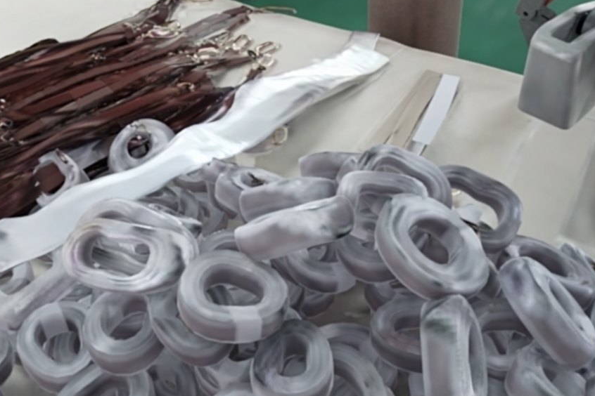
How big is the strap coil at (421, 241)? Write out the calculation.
Physical size ~ 10.1 cm
Endpoints: (383, 207), (477, 292)
Size in the image = sqrt((477 - 383)**2 + (292 - 207)**2) = 127 px
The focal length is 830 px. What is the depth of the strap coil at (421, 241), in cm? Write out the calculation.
Distance = focal length * physical size / size in the image = 830 * 10.1 / 127 = 66.0 cm
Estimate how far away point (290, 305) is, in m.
0.812
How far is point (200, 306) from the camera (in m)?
0.665
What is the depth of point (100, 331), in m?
0.735
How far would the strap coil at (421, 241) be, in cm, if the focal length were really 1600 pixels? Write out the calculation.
Distance = focal length * physical size / size in the image = 1600 * 10.1 / 127 = 127.2 cm
